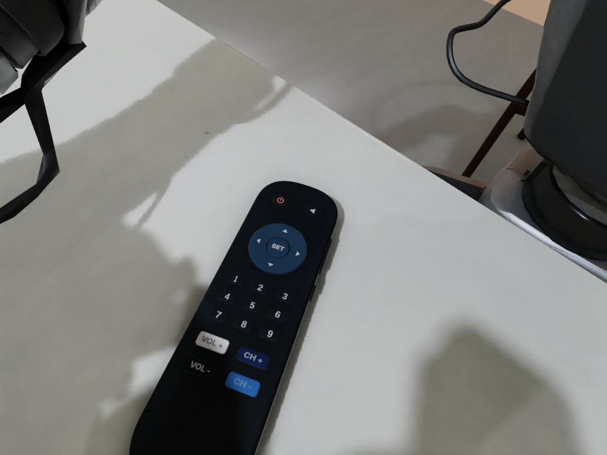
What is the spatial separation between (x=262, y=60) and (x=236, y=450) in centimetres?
174.3

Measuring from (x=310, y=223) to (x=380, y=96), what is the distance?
5.031 feet

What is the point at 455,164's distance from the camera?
1.368 meters

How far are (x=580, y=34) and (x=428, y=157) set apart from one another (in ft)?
4.166

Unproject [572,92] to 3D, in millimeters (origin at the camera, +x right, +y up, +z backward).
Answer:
(137, 69, -186)

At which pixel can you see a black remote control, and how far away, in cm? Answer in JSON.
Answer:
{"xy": [204, 386], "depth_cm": 13.3}

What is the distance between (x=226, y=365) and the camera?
0.452 ft

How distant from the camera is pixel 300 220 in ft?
0.583

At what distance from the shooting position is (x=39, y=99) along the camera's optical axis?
0.428ft

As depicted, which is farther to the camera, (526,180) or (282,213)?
(526,180)

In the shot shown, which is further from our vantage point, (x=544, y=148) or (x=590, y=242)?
(x=590, y=242)

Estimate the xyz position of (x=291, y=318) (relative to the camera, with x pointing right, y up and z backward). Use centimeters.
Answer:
(-0.5, -3.8, -15.1)

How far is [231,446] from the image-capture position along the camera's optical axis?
12.4cm

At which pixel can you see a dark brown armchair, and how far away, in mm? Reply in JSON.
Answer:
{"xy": [501, 121], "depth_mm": 926}

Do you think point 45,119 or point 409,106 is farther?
point 409,106

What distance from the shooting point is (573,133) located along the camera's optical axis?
0.200m

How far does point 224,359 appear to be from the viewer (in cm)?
13.9

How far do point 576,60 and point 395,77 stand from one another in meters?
1.620

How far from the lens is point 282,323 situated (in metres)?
0.149
